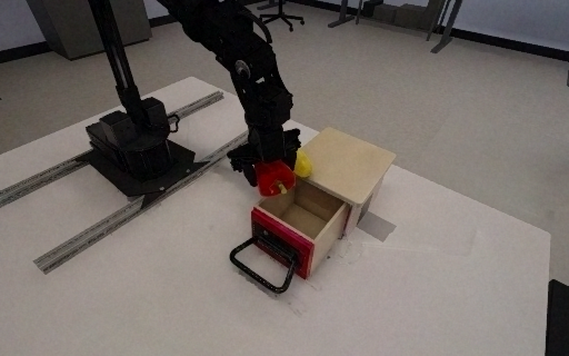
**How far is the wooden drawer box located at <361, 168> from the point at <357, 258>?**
~0.151 metres.

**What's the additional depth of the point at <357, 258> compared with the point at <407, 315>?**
~0.066 metres.

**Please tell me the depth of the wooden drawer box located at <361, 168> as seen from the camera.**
~0.491 metres.

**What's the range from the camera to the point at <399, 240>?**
~0.511 metres.

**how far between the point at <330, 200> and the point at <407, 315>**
~0.201 metres.

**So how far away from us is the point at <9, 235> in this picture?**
~0.494 metres.

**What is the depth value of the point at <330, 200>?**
~0.491 metres.

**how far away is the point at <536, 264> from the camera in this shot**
~0.485 metres.

